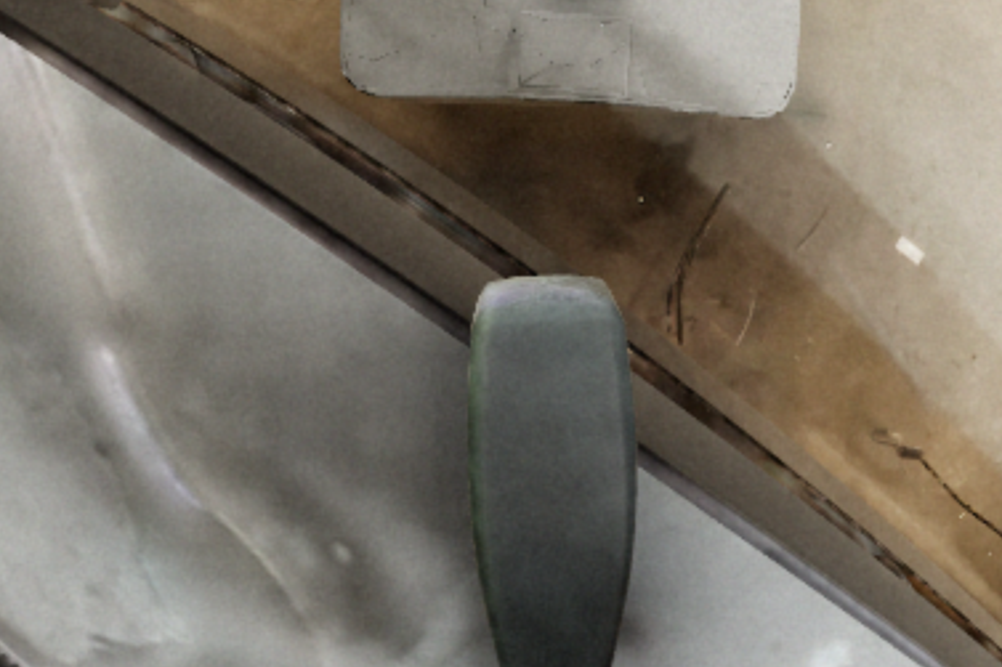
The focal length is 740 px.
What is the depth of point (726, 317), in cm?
107.9
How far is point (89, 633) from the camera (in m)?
0.123
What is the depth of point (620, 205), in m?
1.017
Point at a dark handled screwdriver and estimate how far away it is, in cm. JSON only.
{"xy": [546, 463], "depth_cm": 8.4}
